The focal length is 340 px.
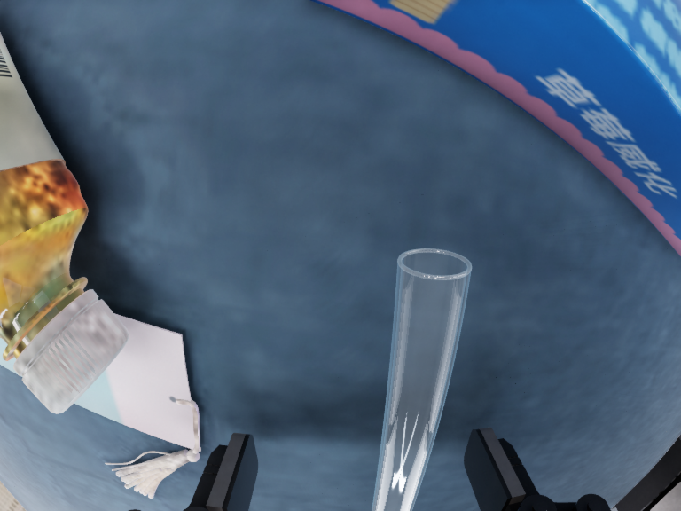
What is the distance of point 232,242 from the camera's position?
0.323ft

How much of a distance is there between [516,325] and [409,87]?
8.7 cm

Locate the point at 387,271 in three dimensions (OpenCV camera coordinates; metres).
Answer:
(0.014, 0.005, 0.102)

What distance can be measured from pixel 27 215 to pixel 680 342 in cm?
27.9

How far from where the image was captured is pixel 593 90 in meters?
0.050

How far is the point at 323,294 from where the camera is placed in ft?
0.343

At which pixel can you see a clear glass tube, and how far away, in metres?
(415, 353), 0.089 metres

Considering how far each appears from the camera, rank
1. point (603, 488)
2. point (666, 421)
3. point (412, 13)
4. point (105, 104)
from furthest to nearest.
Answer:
1. point (603, 488)
2. point (666, 421)
3. point (105, 104)
4. point (412, 13)

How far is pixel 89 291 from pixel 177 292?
0.030m

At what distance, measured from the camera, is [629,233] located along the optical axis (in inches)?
3.79

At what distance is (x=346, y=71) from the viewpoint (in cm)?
8.1

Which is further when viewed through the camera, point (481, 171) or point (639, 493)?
point (639, 493)

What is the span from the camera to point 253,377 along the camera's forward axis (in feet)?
0.384

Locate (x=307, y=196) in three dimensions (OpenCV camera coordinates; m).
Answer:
(-0.009, -0.016, 0.093)

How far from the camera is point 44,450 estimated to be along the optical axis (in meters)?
0.157

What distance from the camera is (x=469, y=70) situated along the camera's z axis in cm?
7.6

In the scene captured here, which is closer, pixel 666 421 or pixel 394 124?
pixel 394 124

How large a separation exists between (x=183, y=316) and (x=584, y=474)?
0.258m
